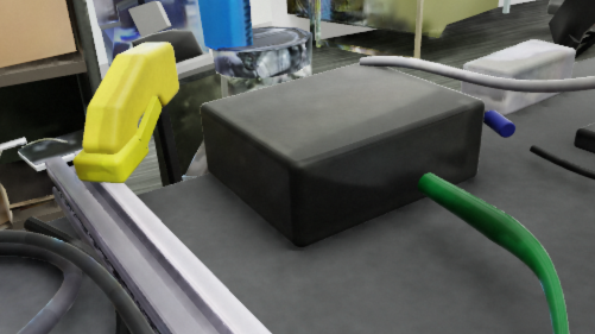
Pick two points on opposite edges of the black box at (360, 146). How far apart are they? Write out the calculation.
Physical size ≈ 13.3 cm
Endpoints: (222, 183), (484, 114)
Size in pixels = sqrt((484 - 222)^2 + (183 - 114)^2) = 271 px
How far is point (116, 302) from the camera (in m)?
0.179
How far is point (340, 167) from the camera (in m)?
0.241
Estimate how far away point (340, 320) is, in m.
0.209
